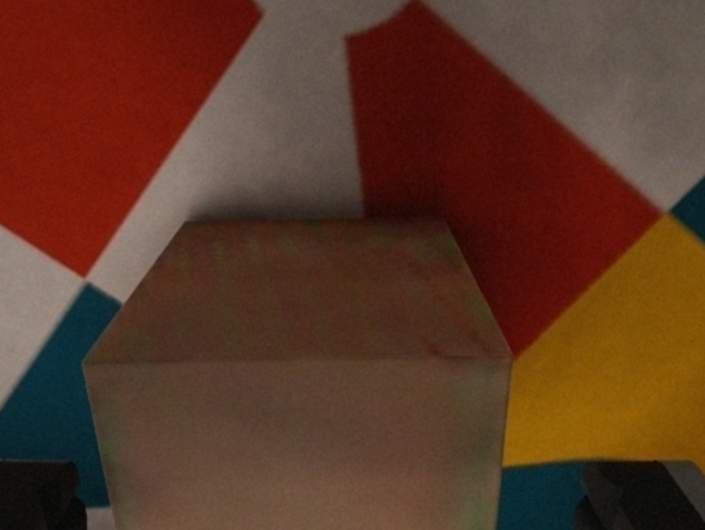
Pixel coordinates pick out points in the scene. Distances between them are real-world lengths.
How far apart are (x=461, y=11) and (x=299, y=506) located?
9.7cm

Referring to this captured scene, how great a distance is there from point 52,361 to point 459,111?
11.5 cm

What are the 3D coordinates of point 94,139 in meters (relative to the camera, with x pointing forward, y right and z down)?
(0.131, -0.056, -0.027)

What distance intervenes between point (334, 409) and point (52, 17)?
0.097 metres

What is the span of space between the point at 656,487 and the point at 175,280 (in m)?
0.081

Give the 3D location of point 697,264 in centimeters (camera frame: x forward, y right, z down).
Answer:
(14.6, 8.0, 0.0)

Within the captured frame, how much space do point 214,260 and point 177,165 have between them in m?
0.030

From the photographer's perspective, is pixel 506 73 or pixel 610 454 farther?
pixel 610 454

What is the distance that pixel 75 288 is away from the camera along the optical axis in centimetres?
14.4

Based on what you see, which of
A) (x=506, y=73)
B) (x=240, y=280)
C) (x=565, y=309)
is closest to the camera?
(x=240, y=280)

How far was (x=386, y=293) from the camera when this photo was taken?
0.333ft

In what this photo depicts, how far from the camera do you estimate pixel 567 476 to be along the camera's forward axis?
0.168m

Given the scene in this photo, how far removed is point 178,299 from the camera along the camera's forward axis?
100 millimetres

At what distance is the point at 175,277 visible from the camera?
0.108 metres

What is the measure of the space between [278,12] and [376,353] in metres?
0.075

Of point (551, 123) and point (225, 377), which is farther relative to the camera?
point (551, 123)

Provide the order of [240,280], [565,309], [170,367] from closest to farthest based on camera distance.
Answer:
[170,367], [240,280], [565,309]

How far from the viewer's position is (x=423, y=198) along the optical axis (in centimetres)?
13.7

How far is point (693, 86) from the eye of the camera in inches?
5.09

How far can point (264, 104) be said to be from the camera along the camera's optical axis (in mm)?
129

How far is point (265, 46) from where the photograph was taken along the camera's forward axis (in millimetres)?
124

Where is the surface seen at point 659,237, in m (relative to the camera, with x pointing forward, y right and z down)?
(0.142, 0.070, -0.006)

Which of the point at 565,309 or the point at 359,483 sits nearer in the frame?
the point at 359,483
